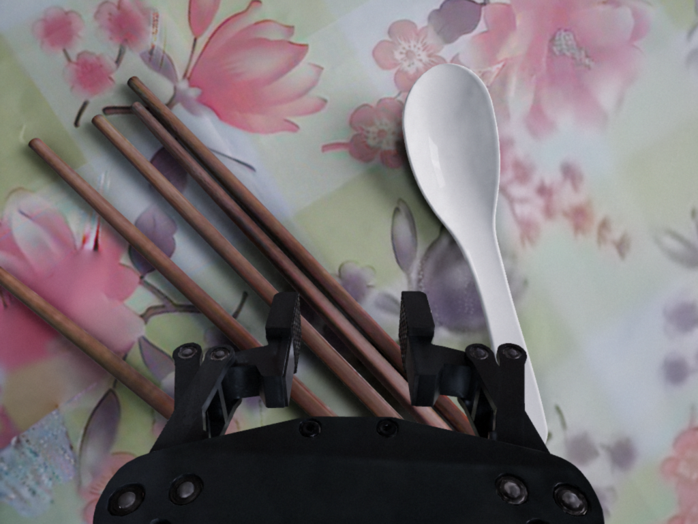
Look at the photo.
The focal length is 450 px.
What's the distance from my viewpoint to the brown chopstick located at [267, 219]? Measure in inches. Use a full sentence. From the lens, the brown chopstick located at [267, 219] is about 7.1 in away.
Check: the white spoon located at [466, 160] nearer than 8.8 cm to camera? no
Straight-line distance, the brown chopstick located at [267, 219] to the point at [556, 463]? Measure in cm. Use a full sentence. In the real scene, the brown chopstick located at [267, 219] and the point at [556, 463] are separated by 13.0 cm, point to point.
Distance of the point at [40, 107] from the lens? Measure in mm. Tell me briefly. The depth of the point at [40, 107] is 178 mm.
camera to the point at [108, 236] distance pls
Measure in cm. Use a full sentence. The distance from the camera to the point at [108, 236] is 18.0 cm.
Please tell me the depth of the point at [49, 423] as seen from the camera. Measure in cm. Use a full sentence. The z-distance from the camera to the point at [49, 423] is 17.7 cm.
